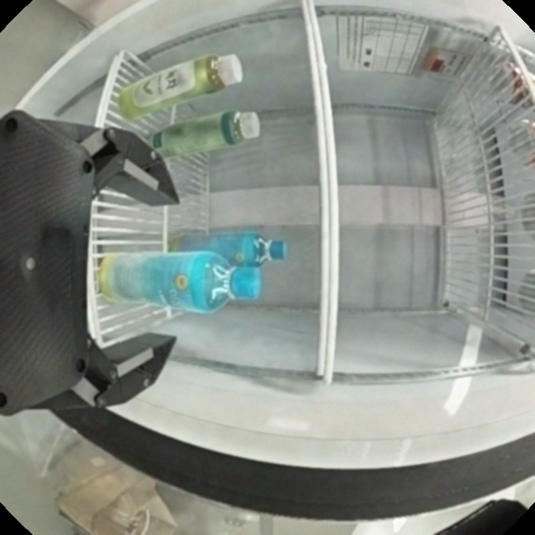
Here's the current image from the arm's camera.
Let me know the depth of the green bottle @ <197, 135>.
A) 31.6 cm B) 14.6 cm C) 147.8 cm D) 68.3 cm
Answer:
A) 31.6 cm
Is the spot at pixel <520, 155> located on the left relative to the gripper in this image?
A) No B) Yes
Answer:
A) No
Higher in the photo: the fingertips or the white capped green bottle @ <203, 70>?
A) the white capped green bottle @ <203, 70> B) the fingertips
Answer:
A) the white capped green bottle @ <203, 70>
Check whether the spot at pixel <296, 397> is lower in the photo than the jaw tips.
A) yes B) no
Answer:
A) yes
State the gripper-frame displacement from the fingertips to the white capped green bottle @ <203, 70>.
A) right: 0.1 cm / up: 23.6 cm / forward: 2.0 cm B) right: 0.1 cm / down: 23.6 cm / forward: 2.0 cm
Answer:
A) right: 0.1 cm / up: 23.6 cm / forward: 2.0 cm
